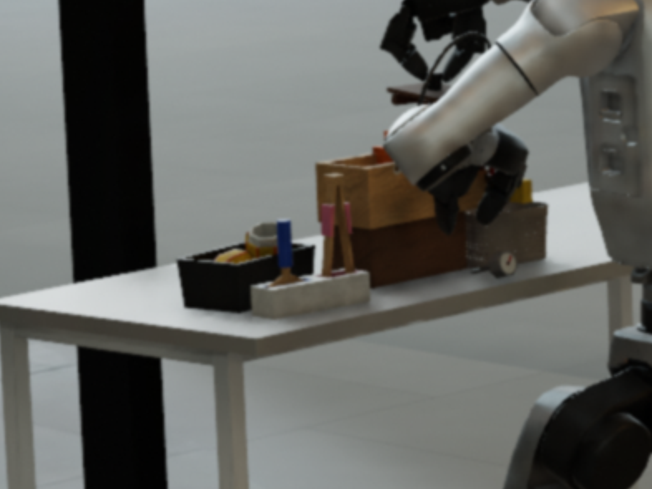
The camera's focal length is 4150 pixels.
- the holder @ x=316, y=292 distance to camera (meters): 4.2
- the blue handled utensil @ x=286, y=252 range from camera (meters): 4.2
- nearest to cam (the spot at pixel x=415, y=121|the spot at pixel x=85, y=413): spot at pixel x=415, y=121
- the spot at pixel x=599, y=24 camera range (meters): 4.0
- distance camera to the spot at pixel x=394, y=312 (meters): 4.2
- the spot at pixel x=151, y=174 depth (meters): 4.6
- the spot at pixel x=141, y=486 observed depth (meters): 4.6
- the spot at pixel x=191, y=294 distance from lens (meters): 4.3
